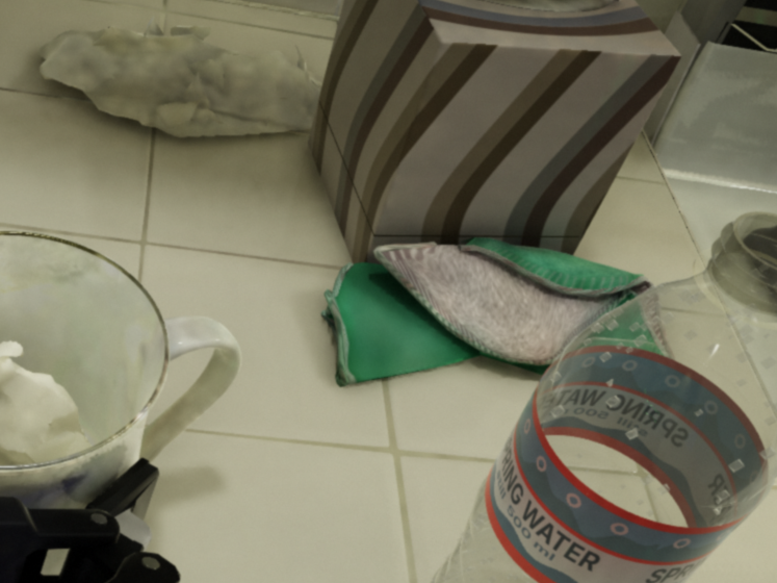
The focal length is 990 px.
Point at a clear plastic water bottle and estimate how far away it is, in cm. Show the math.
Position in the image: (586, 496)
Endpoints: (534, 391), (708, 556)
Size in the image = √((708 − 534)² + (556 − 391)²) = 240 px
Physical size ≈ 5.8 cm
Depth = focal length × physical size / size in the image = 990 × 5.8 / 240 = 23.9 cm
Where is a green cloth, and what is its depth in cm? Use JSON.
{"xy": [524, 327], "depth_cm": 44.7}
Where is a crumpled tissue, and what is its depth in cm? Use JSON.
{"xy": [122, 81], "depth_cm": 52.3}
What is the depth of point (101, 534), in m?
0.249
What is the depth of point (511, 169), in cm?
44.4
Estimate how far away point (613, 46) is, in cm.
40.9
